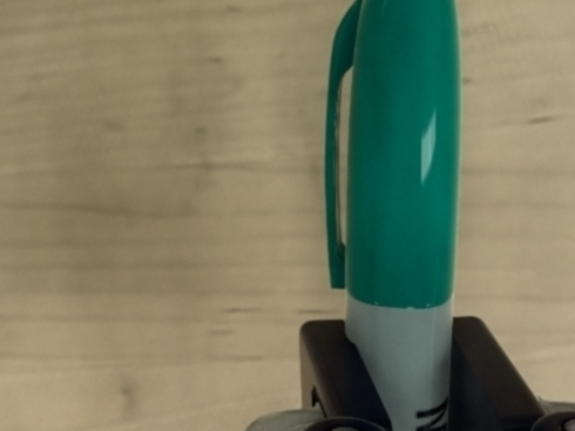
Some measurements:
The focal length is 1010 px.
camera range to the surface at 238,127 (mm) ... 197
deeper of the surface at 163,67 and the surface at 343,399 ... surface at 163,67
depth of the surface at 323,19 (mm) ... 192
